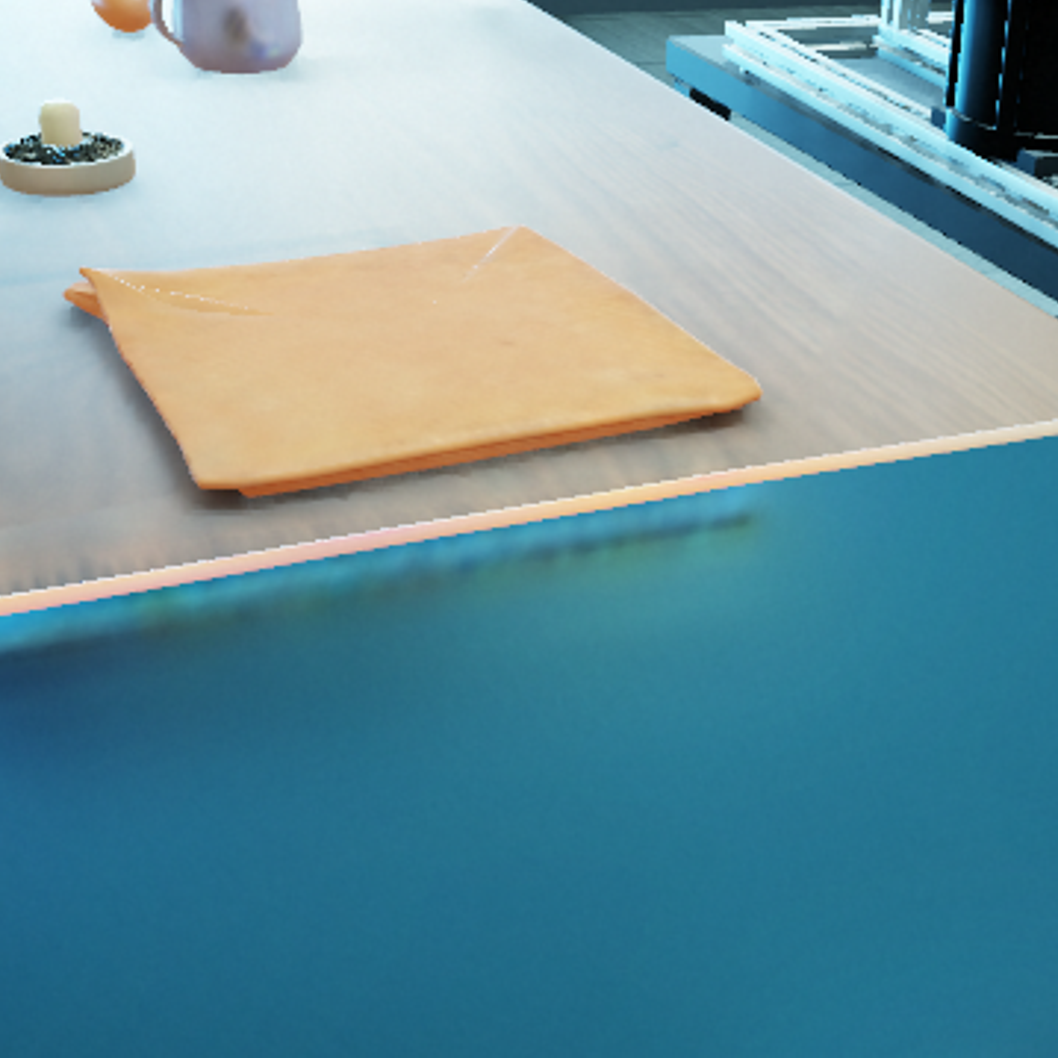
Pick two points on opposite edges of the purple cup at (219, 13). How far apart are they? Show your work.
Actual span ≈ 6.4 cm
Edge pixels: (150, 13), (300, 13)
Span in the image = 300 - 150 = 150 px
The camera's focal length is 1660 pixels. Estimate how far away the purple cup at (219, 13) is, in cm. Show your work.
Depth = focal length * actual span / span in the image = 1660 * 6.4 / 150 = 70.8 cm
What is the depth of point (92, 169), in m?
0.568
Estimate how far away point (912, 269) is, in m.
0.552
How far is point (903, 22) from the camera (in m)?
0.947
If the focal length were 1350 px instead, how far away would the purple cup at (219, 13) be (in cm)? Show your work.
Depth = focal length * actual span / span in the image = 1350 * 6.4 / 150 = 57.6 cm
